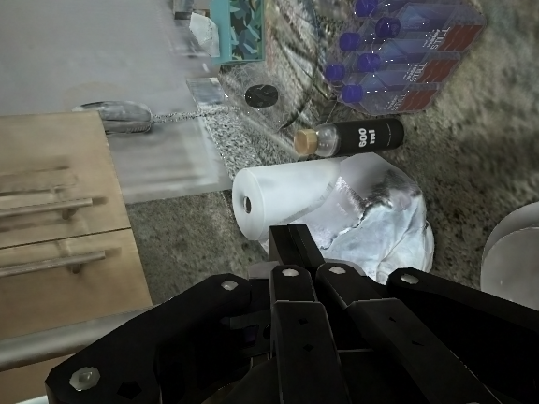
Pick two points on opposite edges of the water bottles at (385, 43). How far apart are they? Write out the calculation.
True size: about 21.4 cm
Edge pixels: (343, 22), (450, 75)
Size in the image = sqrt((450 - 343)^2 + (75 - 22)^2) = 119 px
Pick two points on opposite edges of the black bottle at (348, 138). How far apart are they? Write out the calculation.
True size: about 6.6 cm
Edge pixels: (347, 120), (350, 154)
Size in the image = sqrt((350 - 347)^2 + (154 - 120)^2) = 34 px
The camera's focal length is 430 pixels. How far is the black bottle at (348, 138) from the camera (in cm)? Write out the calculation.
Depth = focal length * true size / size in the image = 430 * 6.6 / 34 = 83.5 cm
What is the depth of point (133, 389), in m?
0.08
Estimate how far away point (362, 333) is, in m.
0.10
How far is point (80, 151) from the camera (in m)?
0.70
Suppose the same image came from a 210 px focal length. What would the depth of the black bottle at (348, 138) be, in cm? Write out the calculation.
Depth = focal length * true size / size in the image = 210 * 6.6 / 34 = 40.8 cm
